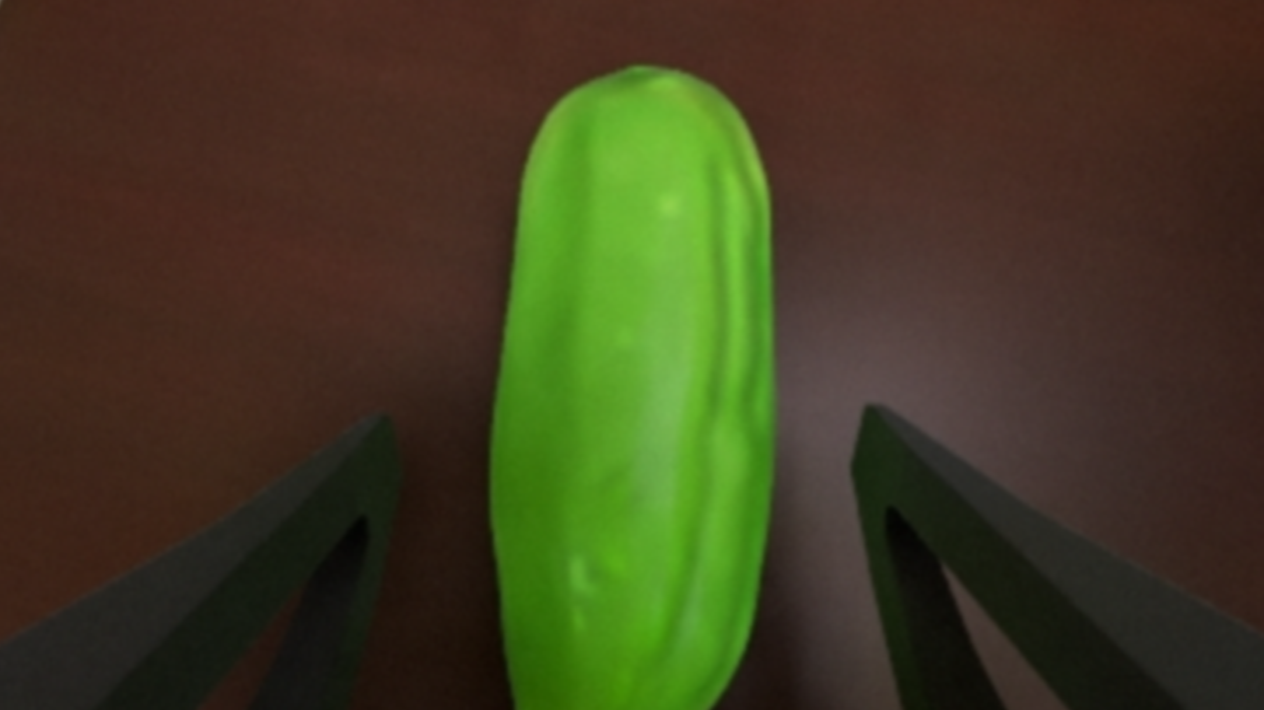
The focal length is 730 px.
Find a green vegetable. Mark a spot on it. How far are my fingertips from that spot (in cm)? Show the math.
Where the fingertips would meet: pixel (625, 439), depth ≈ 11.4 cm
Green vegetable: pixel (639, 578), depth ≈ 10.2 cm
Forward = object depth - fingertip depth = 10.2 - 11.4 = -1.2 cm
Right of the fingertips ≈ 0.2 cm
Down from the fingertips ≈ 1.7 cm
Distance = √(forward² + right² + down²) = √((-1.2)² + 0.2² + 1.7²) = 2.1 cm
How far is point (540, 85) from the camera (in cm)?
17.5
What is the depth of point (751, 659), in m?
0.141
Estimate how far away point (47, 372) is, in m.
0.156
